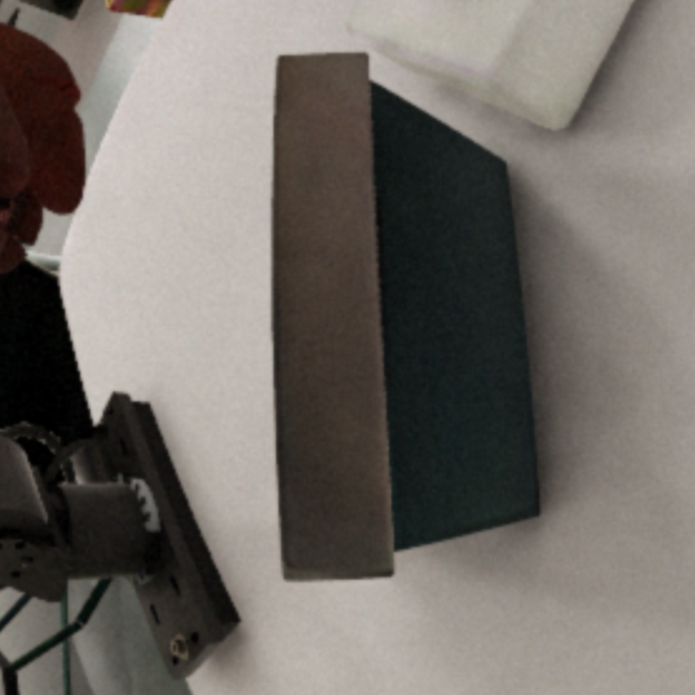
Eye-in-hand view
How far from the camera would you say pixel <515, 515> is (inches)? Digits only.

8.4

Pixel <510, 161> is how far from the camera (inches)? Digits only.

9.9

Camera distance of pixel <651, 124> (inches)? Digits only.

8.2

